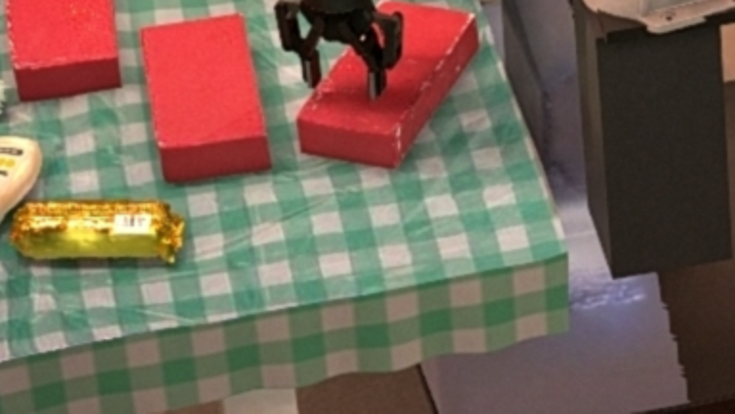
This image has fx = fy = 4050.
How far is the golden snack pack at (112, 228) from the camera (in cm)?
412.1
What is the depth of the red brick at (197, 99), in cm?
427.5
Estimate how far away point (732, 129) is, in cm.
521.0
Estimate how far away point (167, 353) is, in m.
4.07
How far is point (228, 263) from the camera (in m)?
4.13
